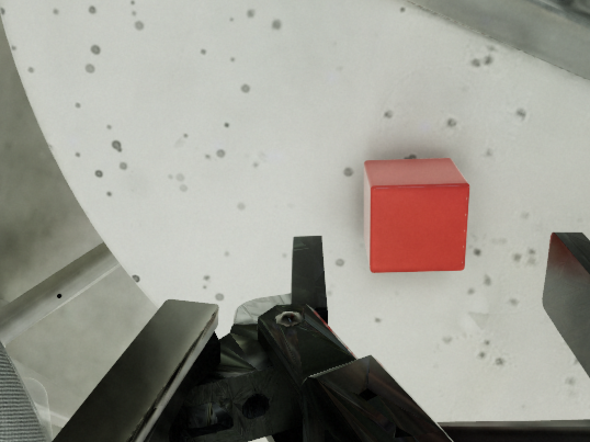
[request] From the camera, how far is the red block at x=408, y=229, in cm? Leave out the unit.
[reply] 20.2
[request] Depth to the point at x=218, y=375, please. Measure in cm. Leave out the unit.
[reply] 11.4
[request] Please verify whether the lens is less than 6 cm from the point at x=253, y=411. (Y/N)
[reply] N.
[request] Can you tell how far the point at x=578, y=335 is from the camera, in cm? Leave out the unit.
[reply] 14.5
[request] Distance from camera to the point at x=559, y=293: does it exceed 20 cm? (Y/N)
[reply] N.
